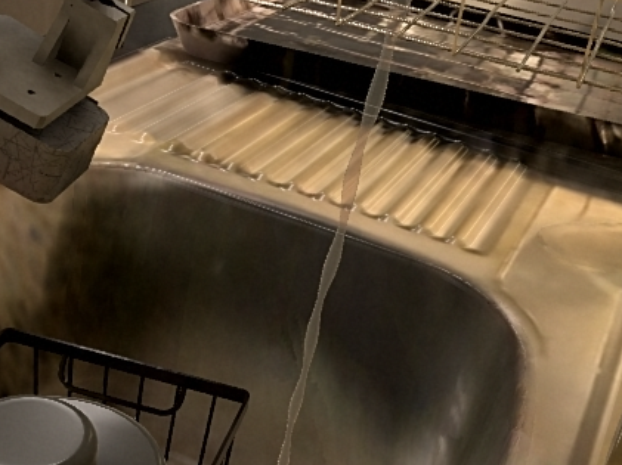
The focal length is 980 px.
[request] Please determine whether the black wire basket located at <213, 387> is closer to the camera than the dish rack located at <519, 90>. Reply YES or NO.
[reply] YES
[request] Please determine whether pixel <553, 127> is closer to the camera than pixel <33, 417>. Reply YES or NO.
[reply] NO
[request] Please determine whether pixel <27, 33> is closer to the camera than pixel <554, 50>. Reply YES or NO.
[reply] YES
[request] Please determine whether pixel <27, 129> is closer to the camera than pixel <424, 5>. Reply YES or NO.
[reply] YES
